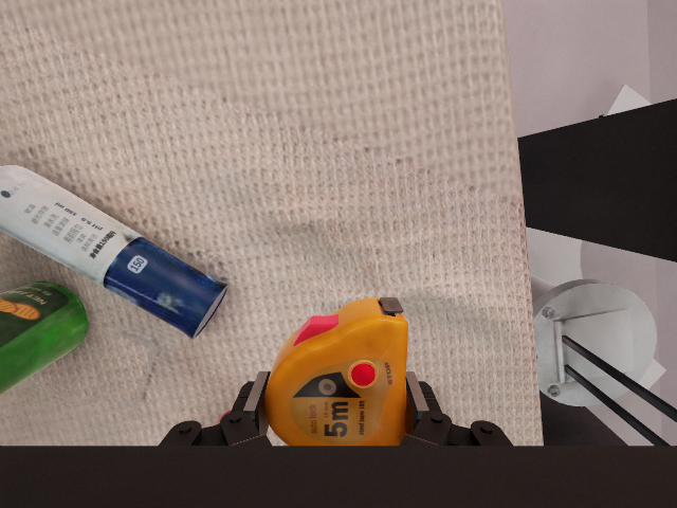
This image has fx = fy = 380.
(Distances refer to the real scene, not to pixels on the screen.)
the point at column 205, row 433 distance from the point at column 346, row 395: 6.0 cm.
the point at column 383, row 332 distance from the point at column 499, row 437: 5.9 cm.
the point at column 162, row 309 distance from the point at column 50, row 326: 8.7 cm.
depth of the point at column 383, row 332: 16.5 cm.
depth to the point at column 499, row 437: 14.5 cm.
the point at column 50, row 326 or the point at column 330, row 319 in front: The point at column 330, row 319.
